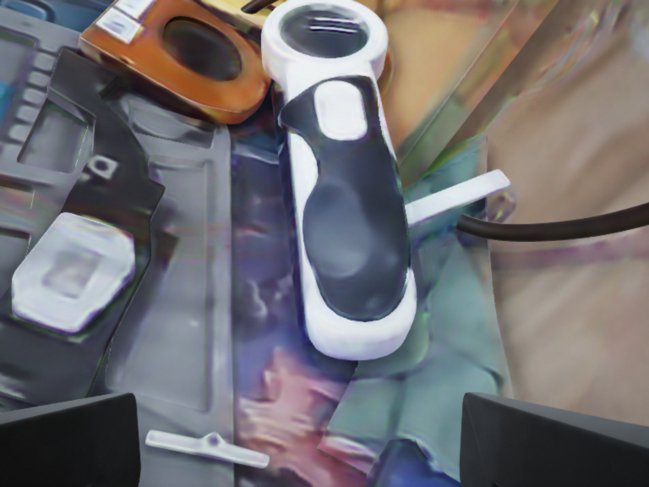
From the viewpoint of this photo, pixel (x=310, y=258) is 14.1 cm away.
Comparing the thin white bar at (x=215, y=442) and the orange-brown rounded block at (x=182, y=57), the more distant object is the orange-brown rounded block.
Of the two, pixel (x=98, y=276) and pixel (x=378, y=186), the one nearest the camera is pixel (x=98, y=276).
From where the picture was taken, pixel (x=204, y=210) is about 16.1 cm away.
Checking pixel (x=189, y=396) against pixel (x=237, y=321), the farther from the camera turns out to be pixel (x=237, y=321).
